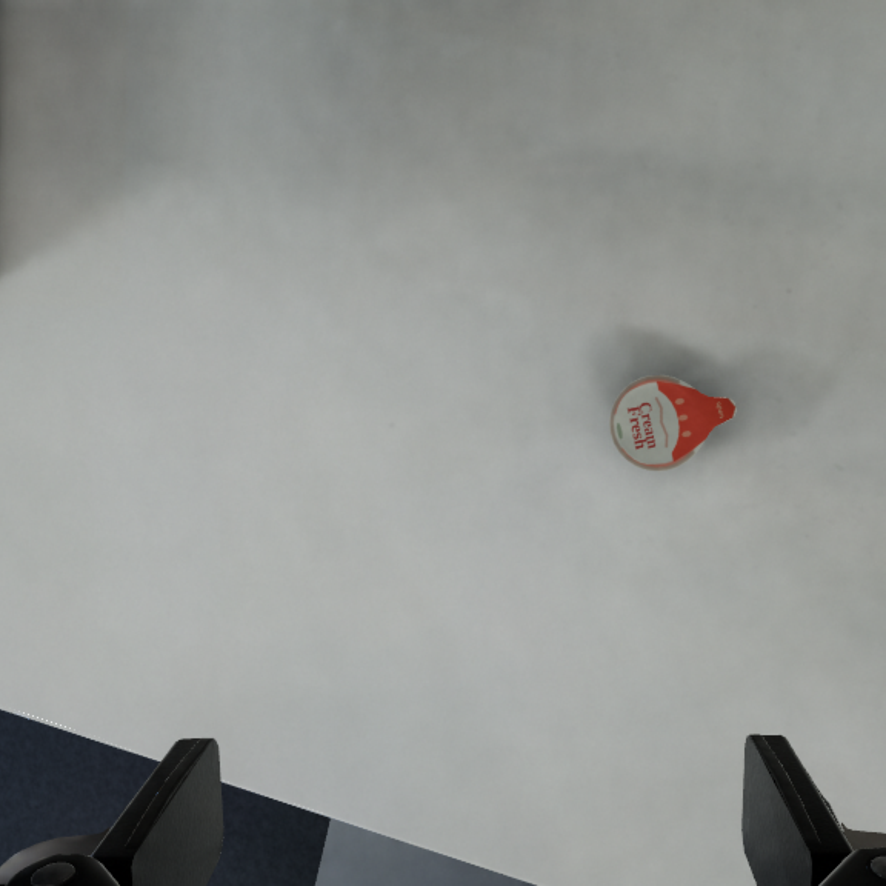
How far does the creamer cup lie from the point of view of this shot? 37.6 cm
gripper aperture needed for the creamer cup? 3.5 cm
